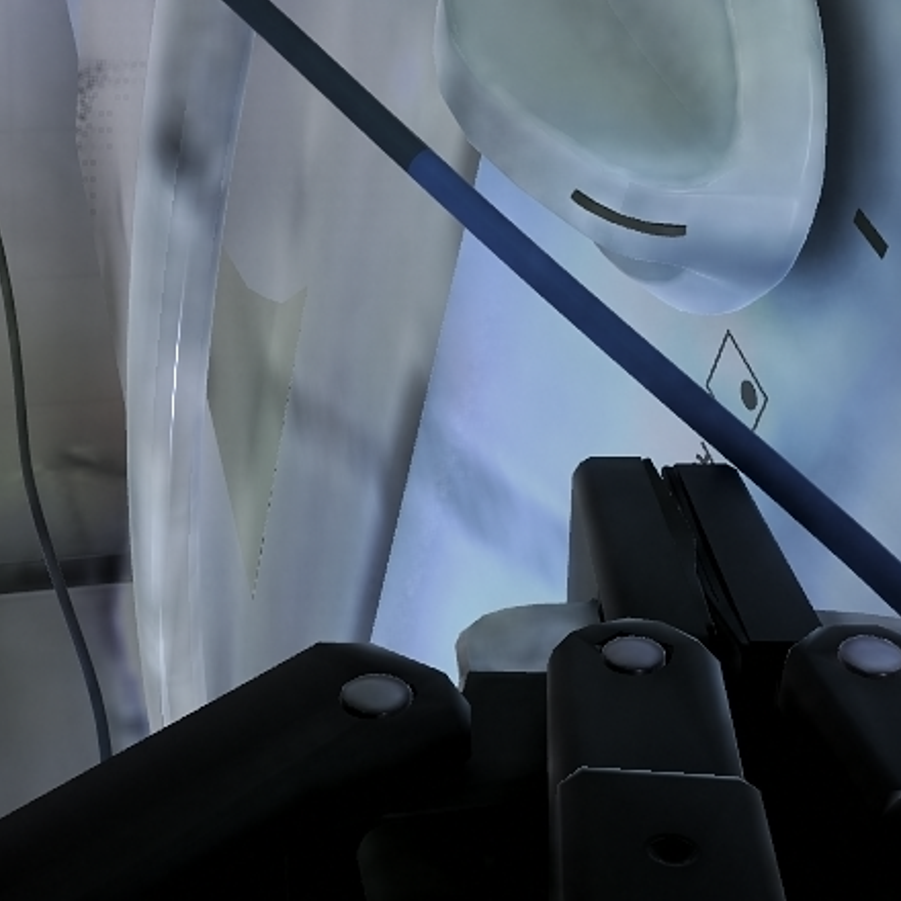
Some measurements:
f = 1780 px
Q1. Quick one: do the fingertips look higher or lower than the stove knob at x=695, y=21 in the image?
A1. In the image, the fingertips appear lower than the stove knob at x=695, y=21.

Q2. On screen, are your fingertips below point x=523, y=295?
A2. Yes.

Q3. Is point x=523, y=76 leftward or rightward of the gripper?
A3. That's left.

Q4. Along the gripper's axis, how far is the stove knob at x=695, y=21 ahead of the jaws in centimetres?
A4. The stove knob at x=695, y=21: 2.5 cm.

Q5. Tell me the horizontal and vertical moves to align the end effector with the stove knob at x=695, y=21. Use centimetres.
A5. Move 0.6 cm to the right and 4.7 cm up to align with the stove knob at x=695, y=21.

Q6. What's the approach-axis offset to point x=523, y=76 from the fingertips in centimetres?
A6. Roughly 2.9 cm ahead of the tips.

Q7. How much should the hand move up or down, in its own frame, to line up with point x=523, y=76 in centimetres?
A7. 4.1 cm up.

